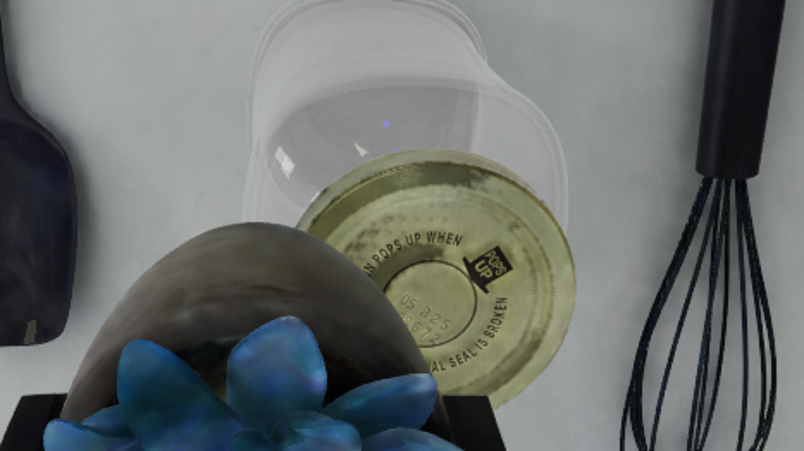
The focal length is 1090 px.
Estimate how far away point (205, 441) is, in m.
0.141
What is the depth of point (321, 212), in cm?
23.1
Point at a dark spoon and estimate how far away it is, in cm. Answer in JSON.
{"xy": [11, 207], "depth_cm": 40.7}
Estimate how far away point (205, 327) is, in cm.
15.0
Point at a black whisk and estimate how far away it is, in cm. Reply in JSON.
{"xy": [744, 38], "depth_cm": 36.1}
